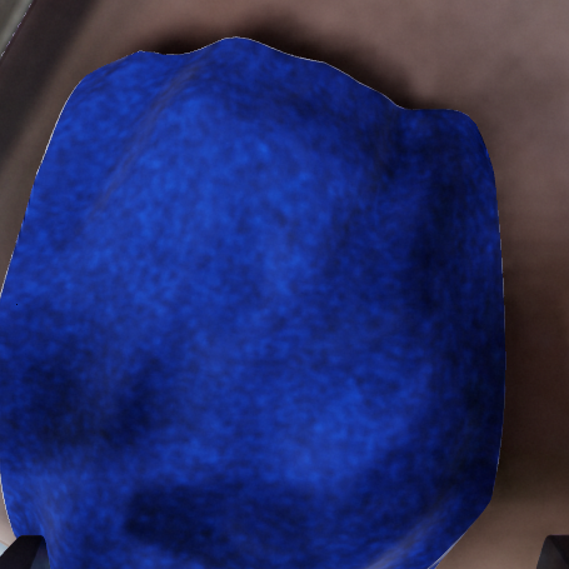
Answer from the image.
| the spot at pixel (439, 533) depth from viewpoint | 14.3 cm |
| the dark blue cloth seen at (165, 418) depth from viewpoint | 14.0 cm |
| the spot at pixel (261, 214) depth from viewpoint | 13.6 cm |
